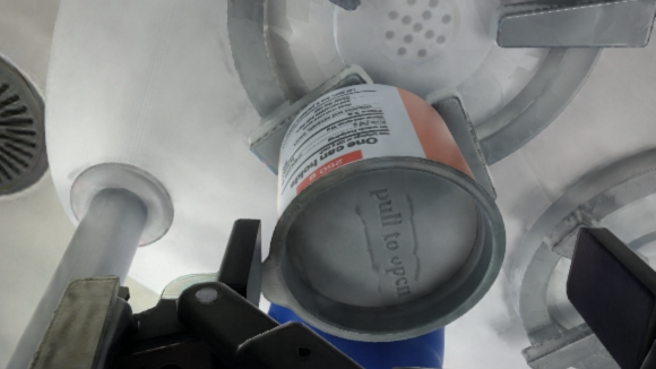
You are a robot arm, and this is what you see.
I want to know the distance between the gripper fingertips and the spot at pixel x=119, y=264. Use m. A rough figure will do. 0.11
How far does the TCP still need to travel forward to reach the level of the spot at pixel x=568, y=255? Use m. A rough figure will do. 0.05
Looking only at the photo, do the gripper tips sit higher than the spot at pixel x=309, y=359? yes
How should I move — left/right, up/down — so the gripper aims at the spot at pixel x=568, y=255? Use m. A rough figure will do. 0.08 to the right, 0.04 down
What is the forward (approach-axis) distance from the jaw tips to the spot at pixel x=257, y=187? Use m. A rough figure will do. 0.08
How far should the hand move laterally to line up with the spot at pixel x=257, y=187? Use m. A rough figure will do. 0.05 to the left
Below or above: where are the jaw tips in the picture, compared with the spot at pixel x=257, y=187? below
